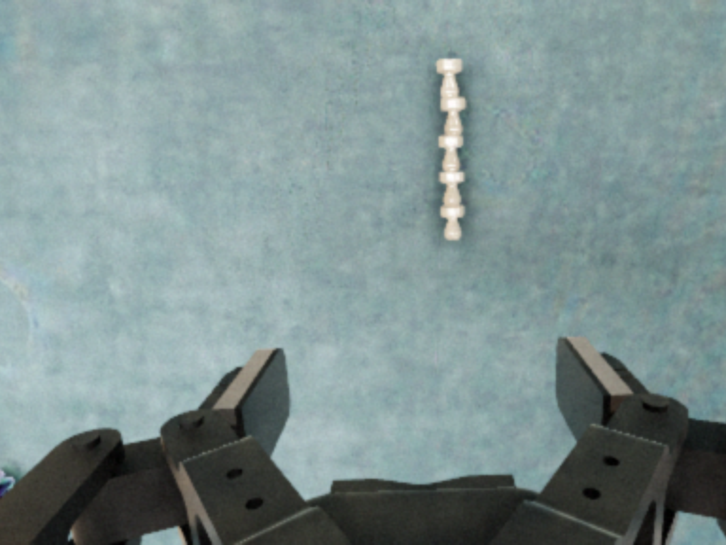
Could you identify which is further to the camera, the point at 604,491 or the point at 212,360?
the point at 212,360

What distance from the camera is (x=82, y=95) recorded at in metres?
0.263

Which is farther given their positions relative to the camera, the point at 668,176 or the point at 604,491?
the point at 668,176

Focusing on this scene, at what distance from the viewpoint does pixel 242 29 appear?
0.246m

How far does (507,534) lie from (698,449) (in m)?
0.056

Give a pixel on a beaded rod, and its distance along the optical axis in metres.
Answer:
[449, 209], 0.244 metres

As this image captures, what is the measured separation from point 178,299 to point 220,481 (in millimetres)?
219

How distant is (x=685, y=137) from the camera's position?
0.234 metres

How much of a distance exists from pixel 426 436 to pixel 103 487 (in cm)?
21.4

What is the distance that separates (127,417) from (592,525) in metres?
0.300

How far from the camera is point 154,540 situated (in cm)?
33.3

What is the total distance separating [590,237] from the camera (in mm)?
251

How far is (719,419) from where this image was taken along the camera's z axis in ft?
0.883

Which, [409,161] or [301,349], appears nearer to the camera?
[409,161]

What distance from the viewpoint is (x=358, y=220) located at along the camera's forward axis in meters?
0.263

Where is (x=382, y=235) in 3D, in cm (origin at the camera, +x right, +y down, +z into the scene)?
(1.1, -1.9, 26.4)

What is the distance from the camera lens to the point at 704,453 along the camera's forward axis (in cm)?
9.2

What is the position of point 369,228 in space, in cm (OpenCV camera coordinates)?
(0.4, -2.3, 26.4)
